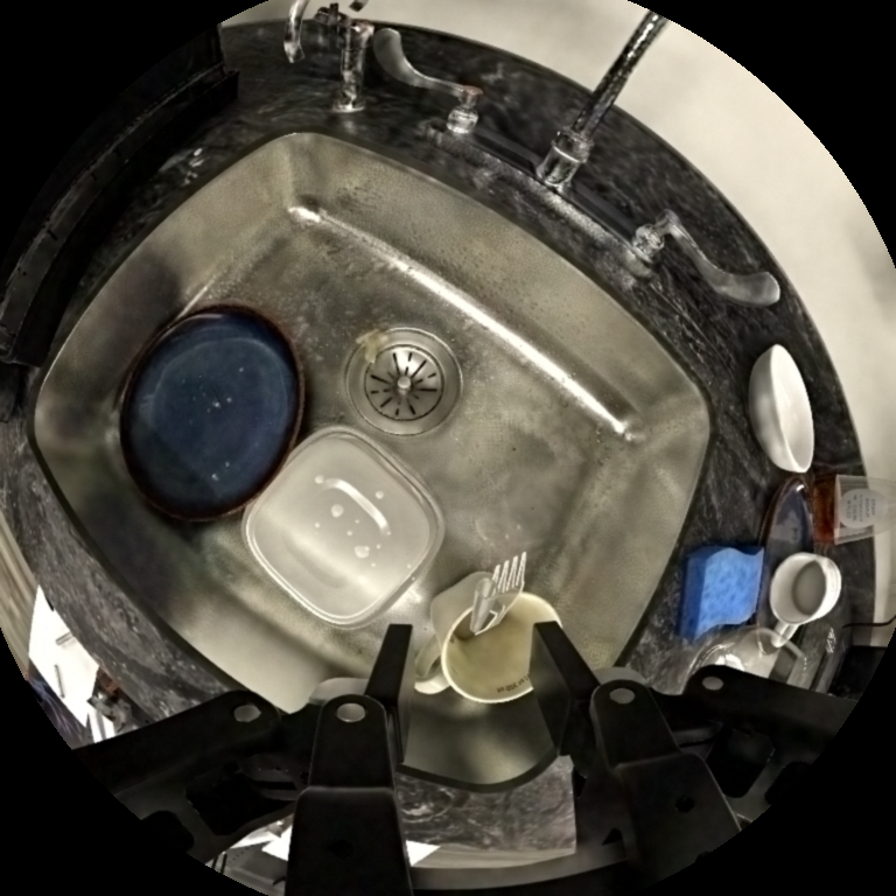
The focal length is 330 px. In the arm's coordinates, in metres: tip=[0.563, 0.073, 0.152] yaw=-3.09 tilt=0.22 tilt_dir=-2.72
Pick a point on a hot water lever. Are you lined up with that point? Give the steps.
Hot water lever: at (473, 93)
Spot straight below the gripper: (413, 556)
Gap right in the picture ≈ 0.017 m
Gap up in the picture ≈ 0.366 m
Picture right, in the arm's axes = (cos(yaw), sin(yaw)) = (cos(-3.09), sin(-3.09)) = (-0.999, -0.052)
Picture up, in the arm's axes = (-sin(yaw), cos(yaw)) = (0.052, -0.999)
Move = gap right × picture right + gap up × picture up = 0.017 × (-0.999, -0.052) + 0.366 × (0.052, -0.999) = (0.002, -0.367) m
New position = tip + move = (0.563, 0.073) + (0.002, -0.367) = (0.565, -0.294) m
Distance to move = √(0.002² + (-0.367)²) = 0.367 m
Lined up (within 0.02 m)? 0.367 ≥ 0.02, so no
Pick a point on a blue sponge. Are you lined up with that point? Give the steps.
Blue sponge: at (719, 590)
Spot straight below the gripper: (413, 556)
Gap right in the picture ≈ 0.225 m
Gap up in the picture ≈ -0.038 m
Picture right, in the arm's axes = (cos(yaw), sin(yaw)) = (cos(-3.09), sin(-3.09)) = (-0.999, -0.052)
Picture up, in the arm's axes = (-sin(yaw), cos(yaw)) = (0.052, -0.999)
Move = gap right × picture right + gap up × picture up = 0.225 × (-0.999, -0.052) + (-0.038) × (0.052, -0.999) = (-0.227, 0.026) m
New position = tip + move = (0.563, 0.073) + (-0.227, 0.026) = (0.336, 0.099) m
Distance to move = √((-0.227)² + 0.026²) = 0.228 m
Lined up (within 0.02 m)? 0.228 ≥ 0.02, so no
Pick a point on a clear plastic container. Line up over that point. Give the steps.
Clear plastic container: at (370, 519)
Spot straight below the gripper: (413, 556)
Gap right in the picture ≈ -0.035 m
Gap up in the picture ≈ 0.029 m
Picture right, in the arm's axes = (cos(yaw), sin(yaw)) = (cos(-3.09), sin(-3.09)) = (-0.999, -0.052)
Picture up, in the arm's axes = (-sin(yaw), cos(yaw)) = (0.052, -0.999)
Move = gap right × picture right + gap up × picture up = -0.035 × (-0.999, -0.052) + 0.029 × (0.052, -0.999) = (0.036, -0.027) m
New position = tip + move = (0.563, 0.073) + (0.036, -0.027) = (0.599, 0.046) m
Distance to move = √(0.036² + (-0.027)²) = 0.045 m
Lined up before the move (within 0.02 m)? 0.045 ≥ 0.02, so no
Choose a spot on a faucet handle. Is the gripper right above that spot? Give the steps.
Faucet handle: at (736, 286)
Spot straight below the gripper: (413, 556)
Gap right in the picture ≈ 0.226 m
Gap up in the picture ≈ 0.199 m
Picture right, in the arm's axes = (cos(yaw), sin(yaw)) = (cos(-3.09), sin(-3.09)) = (-0.999, -0.052)
Picture up, in the arm's axes = (-sin(yaw), cos(yaw)) = (0.052, -0.999)
Move = gap right × picture right + gap up × picture up = 0.226 × (-0.999, -0.052) + 0.199 × (0.052, -0.999) = (-0.215, -0.211) m
New position = tip + move = (0.563, 0.073) + (-0.215, -0.211) = (0.348, -0.138) m
Distance to move = √((-0.215)² + (-0.211)²) = 0.301 m
Lined up (within 0.02 m)? 0.301 ≥ 0.02, so no
